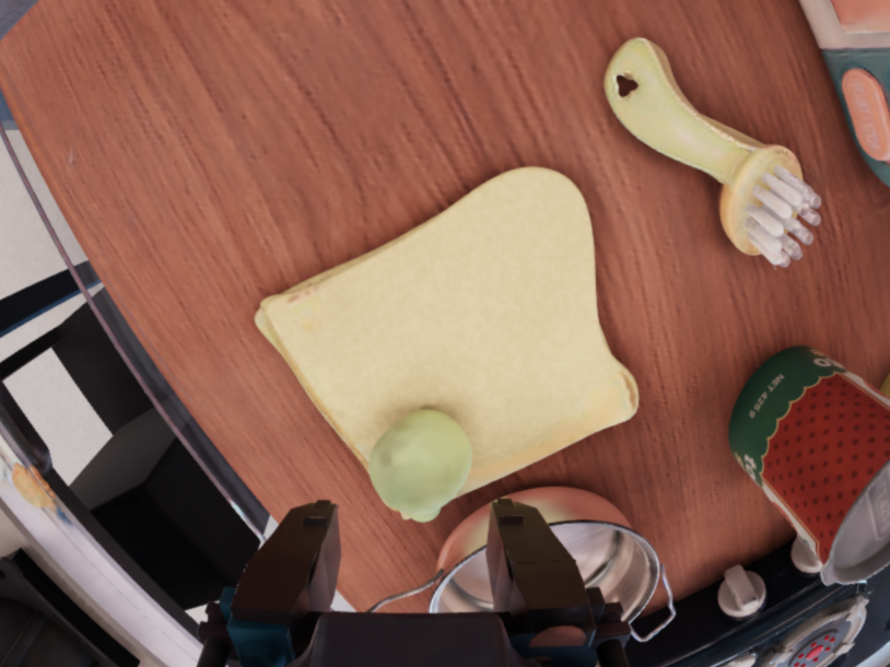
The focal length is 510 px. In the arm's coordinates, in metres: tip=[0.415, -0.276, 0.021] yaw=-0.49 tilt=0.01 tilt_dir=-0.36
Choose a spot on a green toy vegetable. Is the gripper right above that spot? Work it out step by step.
Green toy vegetable: pixel (434, 459)
Spot straight below the gripper: (413, 498)
Offset right in the image ≈ 0.007 m
Offset up in the image ≈ 0.010 m
Image right, in the arm's axes = (cos(yaw), sin(yaw)) = (cos(-0.49), sin(-0.49)) = (0.882, -0.471)
Image up, in the arm's axes = (-sin(yaw), cos(yaw)) = (0.471, 0.882)
Move = offset right × image right + offset up × image up = 0.007 × (0.882, -0.471) + 0.010 × (0.471, 0.882) = (0.011, 0.006) m
Target = tip + move = (0.415, -0.276) + (0.011, 0.006) = (0.426, -0.270) m
Length of the move = √(0.011² + 0.006²) = 0.013 m
Lined up (within 0.02 m)? 0.013 < 0.02, so yes
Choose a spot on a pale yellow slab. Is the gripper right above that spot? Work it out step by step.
Pale yellow slab: pixel (435, 292)
Spot straight below the gripper: (413, 498)
Offset right in the image ≈ 0.007 m
Offset up in the image ≈ 0.056 m
Image right, in the arm's axes = (cos(yaw), sin(yaw)) = (cos(-0.49), sin(-0.49)) = (0.882, -0.471)
Image up, in the arm's axes = (-sin(yaw), cos(yaw)) = (0.471, 0.882)
Move = offset right × image right + offset up × image up = 0.007 × (0.882, -0.471) + 0.056 × (0.471, 0.882) = (0.033, 0.046) m
Target = tip + move = (0.415, -0.276) + (0.033, 0.046) = (0.448, -0.230) m
Length of the move = √(0.033² + 0.046²) = 0.057 m
Lined up (within 0.02 m)? 0.057 ≥ 0.02, so no
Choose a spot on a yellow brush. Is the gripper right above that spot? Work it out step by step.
Yellow brush: pixel (652, 116)
Spot straight below the gripper: (413, 498)
Offset right in the image ≈ 0.077 m
Offset up in the image ≈ 0.118 m
Image right, in the arm's axes = (cos(yaw), sin(yaw)) = (cos(-0.49), sin(-0.49)) = (0.882, -0.471)
Image up, in the arm's axes = (-sin(yaw), cos(yaw)) = (0.471, 0.882)
Move = offset right × image right + offset up × image up = 0.077 × (0.882, -0.471) + 0.118 × (0.471, 0.882) = (0.123, 0.068) m
Target = tip + move = (0.415, -0.276) + (0.123, 0.068) = (0.538, -0.208) m
Length of the move = √(0.123² + 0.068²) = 0.141 m
Lined up (within 0.02 m)? 0.141 ≥ 0.02, so no
